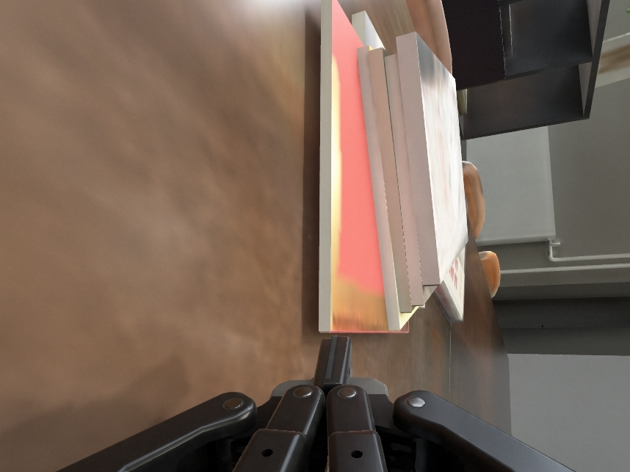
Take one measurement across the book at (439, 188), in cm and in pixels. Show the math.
Physical size ≈ 21.2 cm
Edges: (423, 40), (448, 271)
Apparent size = sqrt((448 - 423)^2 + (271 - 40)^2) = 232 px
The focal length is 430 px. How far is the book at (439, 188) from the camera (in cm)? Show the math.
Depth = focal length * physical size / apparent size = 430 * 21.2 / 232 = 39.3 cm
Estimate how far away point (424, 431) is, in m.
0.105
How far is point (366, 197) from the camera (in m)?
0.377
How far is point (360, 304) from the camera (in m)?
0.353
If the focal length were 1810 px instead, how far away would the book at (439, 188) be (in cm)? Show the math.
Depth = focal length * physical size / apparent size = 1810 * 21.2 / 232 = 165.4 cm
